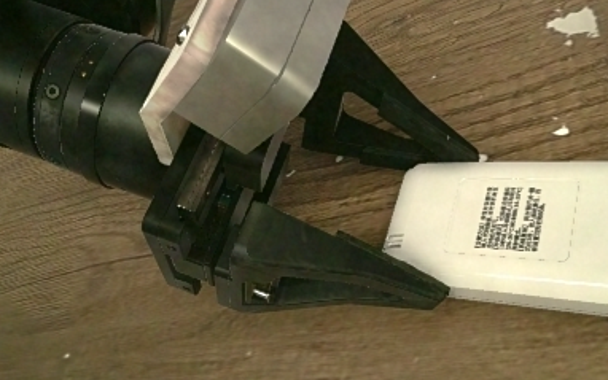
How far back from the lens is the surface at 390,325? -> about 215 mm
Distance of the surface at 115,0 from the lens? -> about 239 mm
Which one's nearer, the surface at 572,53 or the surface at 140,288? -> the surface at 572,53
From this vantage point, how far off is the surface at 511,5? -> about 278 mm
Compare the depth of the surface at 83,26 and the surface at 29,166. Which is farther? -> the surface at 29,166
Roughly how far is the surface at 29,166 from the surface at 83,26 in the actual scene? -> about 231 mm
